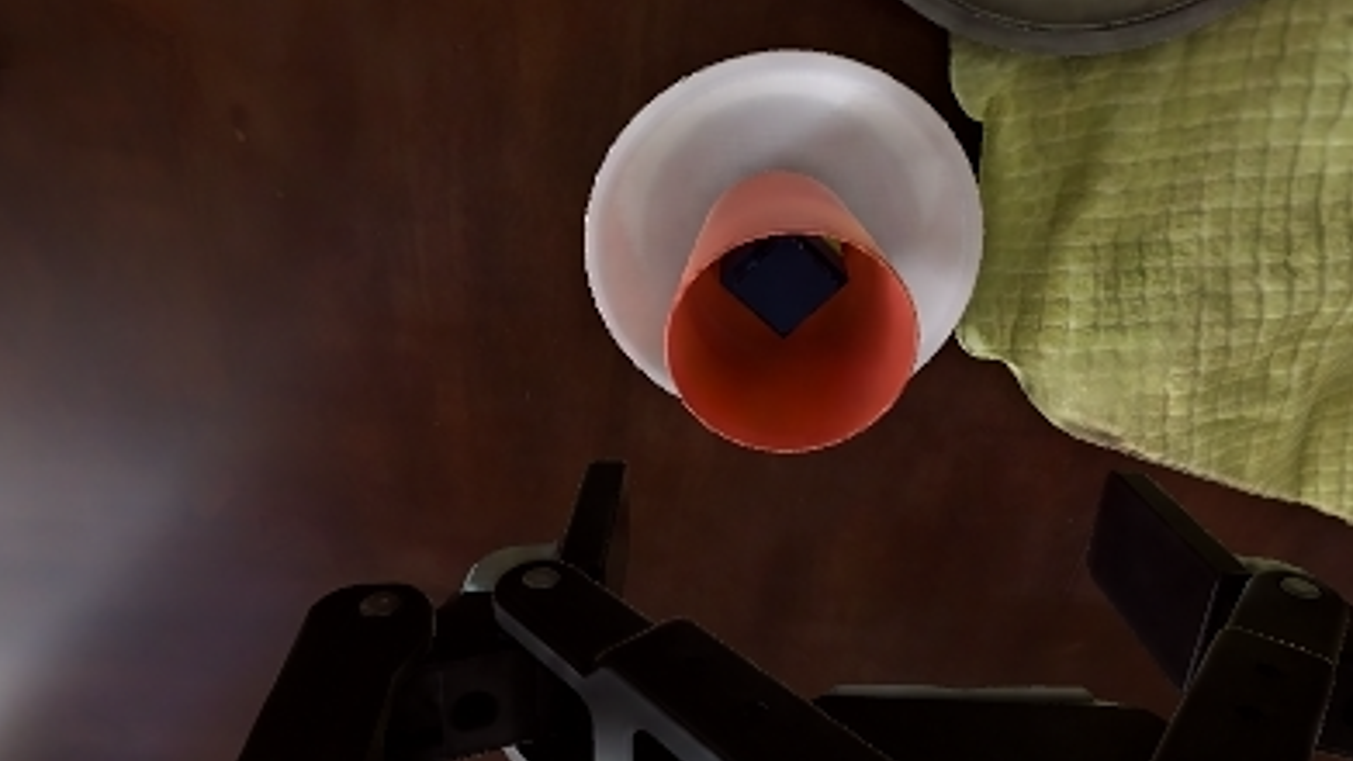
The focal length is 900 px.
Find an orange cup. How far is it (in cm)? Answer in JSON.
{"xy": [738, 358], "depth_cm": 31.9}
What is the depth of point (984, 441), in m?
0.40
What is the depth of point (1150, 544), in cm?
14.5
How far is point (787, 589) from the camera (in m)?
0.45
